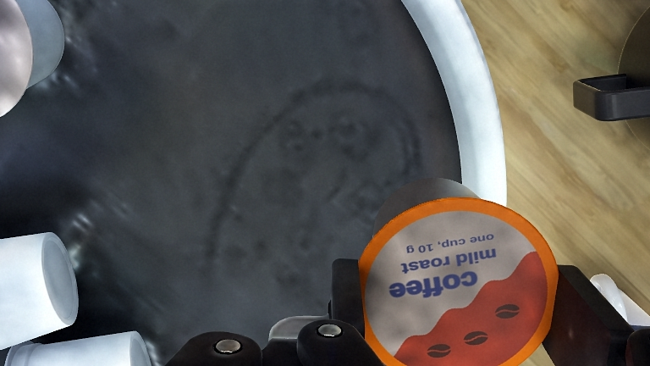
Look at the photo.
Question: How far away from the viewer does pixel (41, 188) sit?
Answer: 25.8 cm

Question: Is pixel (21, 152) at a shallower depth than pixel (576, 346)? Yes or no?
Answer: No

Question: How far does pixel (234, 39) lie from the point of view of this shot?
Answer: 24.0 cm

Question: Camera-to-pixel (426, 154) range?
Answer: 25.0 cm

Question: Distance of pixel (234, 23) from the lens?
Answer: 23.8 cm

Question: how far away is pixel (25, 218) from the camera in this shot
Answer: 26.2 cm

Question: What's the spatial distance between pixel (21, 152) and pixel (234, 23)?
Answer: 9.7 cm

